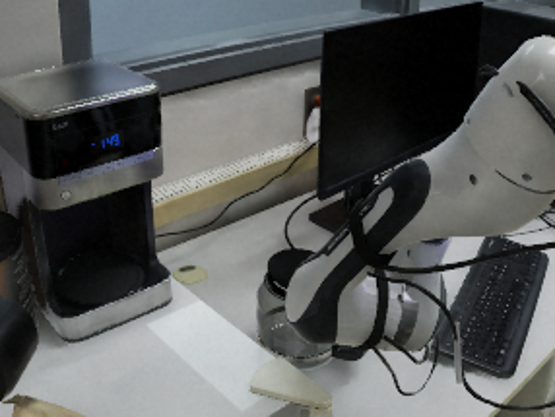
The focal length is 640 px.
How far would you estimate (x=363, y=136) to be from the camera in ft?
4.135

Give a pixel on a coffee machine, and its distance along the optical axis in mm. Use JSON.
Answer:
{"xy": [97, 235], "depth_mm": 1042}

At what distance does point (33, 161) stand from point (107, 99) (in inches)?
4.91

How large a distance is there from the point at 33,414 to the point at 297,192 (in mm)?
1078

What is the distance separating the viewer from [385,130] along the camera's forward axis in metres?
1.305

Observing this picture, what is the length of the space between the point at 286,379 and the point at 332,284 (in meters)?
0.266

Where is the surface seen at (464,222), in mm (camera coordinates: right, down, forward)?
(167, 14, 553)

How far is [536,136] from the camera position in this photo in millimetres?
482

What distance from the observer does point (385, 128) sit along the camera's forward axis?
1.303 meters

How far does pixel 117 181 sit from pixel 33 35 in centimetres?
28.9

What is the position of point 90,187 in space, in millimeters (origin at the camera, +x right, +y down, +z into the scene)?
(-249, -26, 822)

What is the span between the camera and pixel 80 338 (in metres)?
0.906

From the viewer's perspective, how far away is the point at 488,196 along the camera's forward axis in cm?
52.9

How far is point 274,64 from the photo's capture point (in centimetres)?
142.0

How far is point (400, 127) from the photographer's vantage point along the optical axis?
134.0 centimetres
